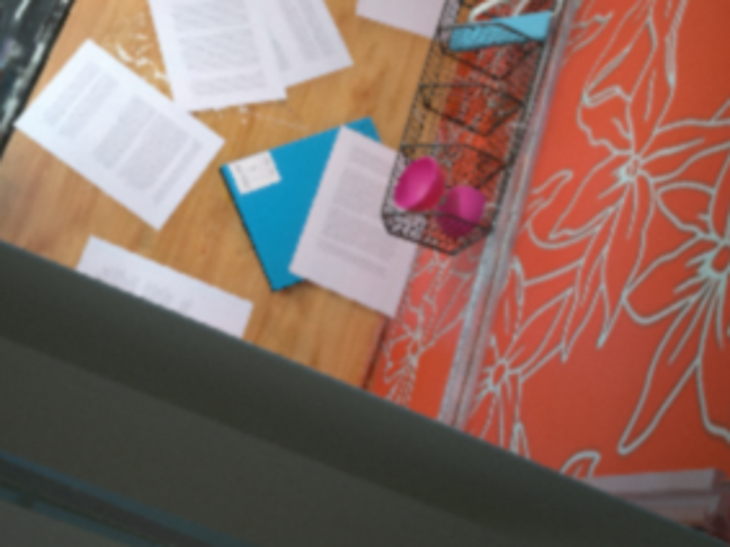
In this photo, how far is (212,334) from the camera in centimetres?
60.3

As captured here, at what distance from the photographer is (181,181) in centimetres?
159.1

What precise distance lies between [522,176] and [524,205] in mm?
45

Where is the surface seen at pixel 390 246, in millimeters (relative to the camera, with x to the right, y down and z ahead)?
(45, -49, 1700)

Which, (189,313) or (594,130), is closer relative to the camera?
(594,130)

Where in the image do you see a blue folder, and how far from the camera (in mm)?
(266, 215), 1619 mm

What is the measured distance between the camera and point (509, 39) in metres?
1.470

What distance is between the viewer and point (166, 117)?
63.33 inches

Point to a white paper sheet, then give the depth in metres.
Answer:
(78, 101), 1.555 metres

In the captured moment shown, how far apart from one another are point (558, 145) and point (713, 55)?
0.307 meters

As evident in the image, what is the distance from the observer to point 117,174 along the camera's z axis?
1.550 meters

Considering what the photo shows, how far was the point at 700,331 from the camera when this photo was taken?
2.891 ft

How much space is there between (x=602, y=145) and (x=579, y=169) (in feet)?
0.155

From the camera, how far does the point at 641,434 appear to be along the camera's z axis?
90.4 centimetres

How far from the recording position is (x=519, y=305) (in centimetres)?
124.6

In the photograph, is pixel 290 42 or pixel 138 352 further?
pixel 290 42

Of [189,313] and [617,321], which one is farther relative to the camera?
[189,313]

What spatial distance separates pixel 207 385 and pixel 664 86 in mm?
677

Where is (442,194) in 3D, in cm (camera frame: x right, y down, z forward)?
(10.9, -11.2, 135.9)
